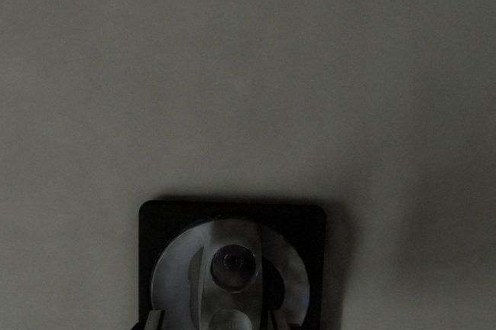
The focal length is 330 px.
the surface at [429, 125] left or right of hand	right
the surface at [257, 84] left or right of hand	right
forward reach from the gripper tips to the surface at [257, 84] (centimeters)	1.9
